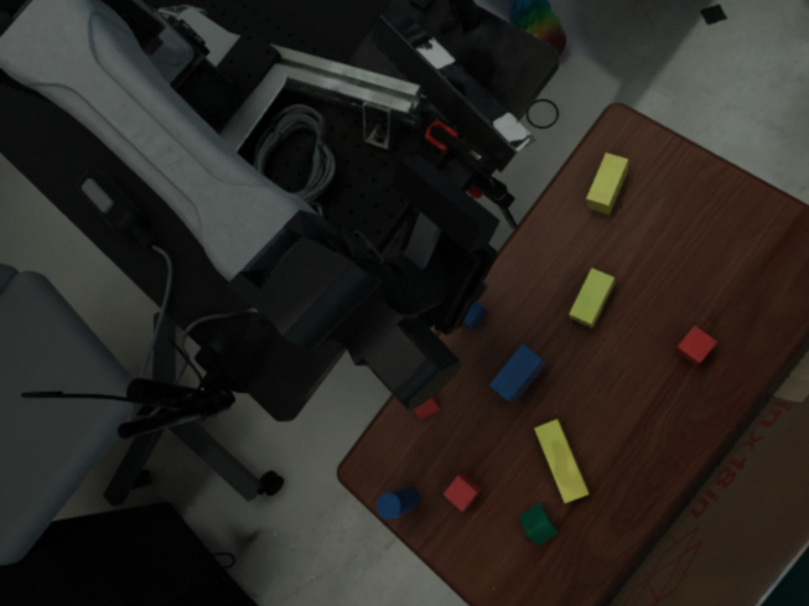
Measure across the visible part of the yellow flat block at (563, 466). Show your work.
Actual size ≈ 8.9 cm
Edge pixels: (546, 424), (577, 499)
Size in pixels = √((577 - 546)² + (499 - 424)²) = 81 px
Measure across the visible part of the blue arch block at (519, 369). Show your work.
Actual size ≈ 5.9 cm
Edge pixels: (500, 393), (533, 352)
Size in pixels = √((533 - 500)² + (393 - 352)²) = 53 px
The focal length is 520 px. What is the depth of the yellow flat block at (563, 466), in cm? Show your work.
Depth = focal length · actual size / size in pixels = 520 · 8.9 / 81 = 57.1 cm
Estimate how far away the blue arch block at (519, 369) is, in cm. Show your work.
Depth = focal length · actual size / size in pixels = 520 · 5.9 / 53 = 57.9 cm
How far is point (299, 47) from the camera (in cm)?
74.5
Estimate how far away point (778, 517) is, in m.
0.452
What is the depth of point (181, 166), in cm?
31.0
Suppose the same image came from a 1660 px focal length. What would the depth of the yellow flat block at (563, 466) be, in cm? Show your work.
Depth = focal length · actual size / size in pixels = 1660 · 8.9 / 81 = 182.4 cm
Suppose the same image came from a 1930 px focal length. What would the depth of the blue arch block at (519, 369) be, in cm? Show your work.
Depth = focal length · actual size / size in pixels = 1930 · 5.9 / 53 = 214.8 cm
